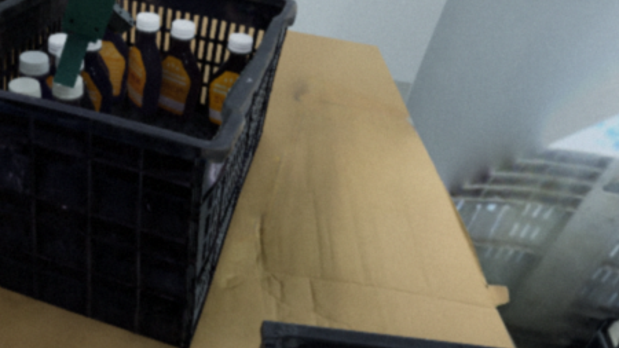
[request] The dark bottle located at (143, 62) vs the black crate located at (106, 233), which is nearer the lens?
[reply] The black crate
[request] The point at (112, 72) vs the point at (200, 229), which is nearer the lens?
[reply] The point at (200, 229)
[request] The point at (310, 37) vs the point at (186, 234), which is nearer the lens?
[reply] The point at (186, 234)
[request] The point at (249, 182) vs the point at (187, 198), which is nearer the lens?
[reply] The point at (187, 198)
[request] Camera distance of the point at (98, 25), in meters?
[reply] 0.521 m
[request] Measure how far the dark bottle located at (143, 62) and the black crate located at (106, 233) are from each other. (in meters)
[reply] 0.408 m
